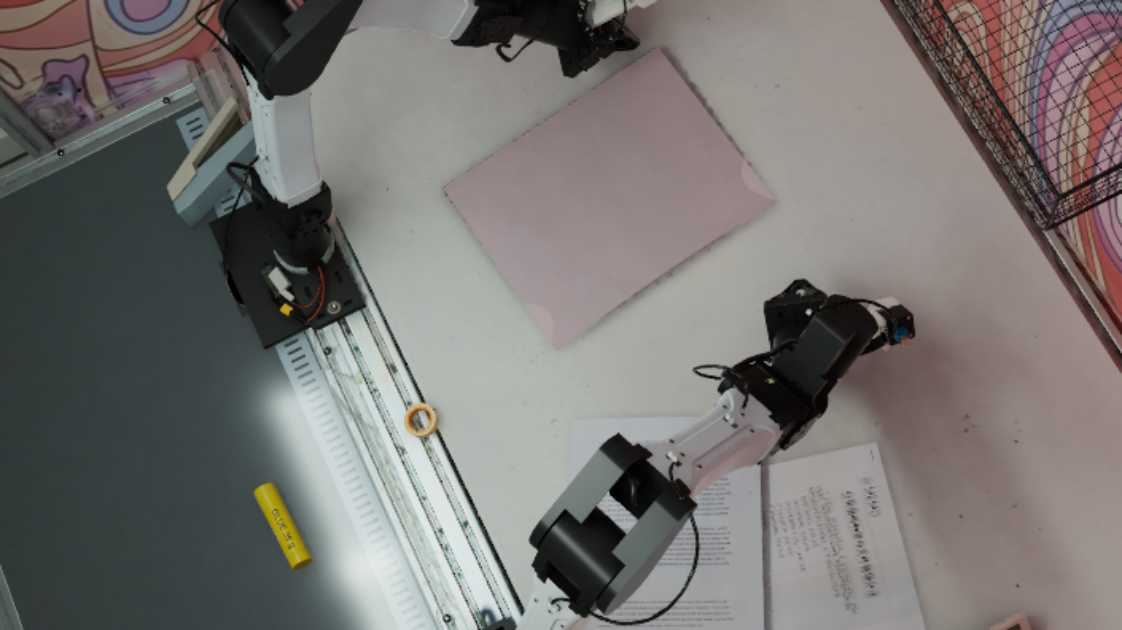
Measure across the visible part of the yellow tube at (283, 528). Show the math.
Real size: about 10.4 cm
Edge pixels: (262, 485), (303, 566)
Apparent size = sqrt((303 - 262)^2 + (566 - 485)^2) = 91 px
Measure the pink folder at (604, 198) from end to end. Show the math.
Real size: about 30.7 cm
Edge pixels: (498, 270), (715, 123)
Apparent size = sqrt((715 - 498)^2 + (270 - 123)^2) = 262 px
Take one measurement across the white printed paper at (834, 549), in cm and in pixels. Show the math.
Real size: about 15.0 cm
Edge pixels: (762, 565), (900, 536)
Apparent size = sqrt((900 - 762)^2 + (565 - 536)^2) = 141 px
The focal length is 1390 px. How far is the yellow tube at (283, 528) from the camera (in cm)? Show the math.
Distance from the camera = focal length * real size / apparent size = 1390 * 10.4 / 91 = 158.9 cm
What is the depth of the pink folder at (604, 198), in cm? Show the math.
Distance from the camera = focal length * real size / apparent size = 1390 * 30.7 / 262 = 162.9 cm
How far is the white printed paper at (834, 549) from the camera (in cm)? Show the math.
Distance from the camera = focal length * real size / apparent size = 1390 * 15.0 / 141 = 147.9 cm
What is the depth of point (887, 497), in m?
1.497
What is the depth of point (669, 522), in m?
1.122
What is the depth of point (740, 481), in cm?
151.2
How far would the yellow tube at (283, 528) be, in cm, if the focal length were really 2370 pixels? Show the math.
Distance from the camera = focal length * real size / apparent size = 2370 * 10.4 / 91 = 270.9 cm
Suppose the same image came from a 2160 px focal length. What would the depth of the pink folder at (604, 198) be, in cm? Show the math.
Distance from the camera = focal length * real size / apparent size = 2160 * 30.7 / 262 = 253.1 cm
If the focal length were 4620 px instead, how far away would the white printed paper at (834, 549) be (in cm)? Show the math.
Distance from the camera = focal length * real size / apparent size = 4620 * 15.0 / 141 = 491.5 cm
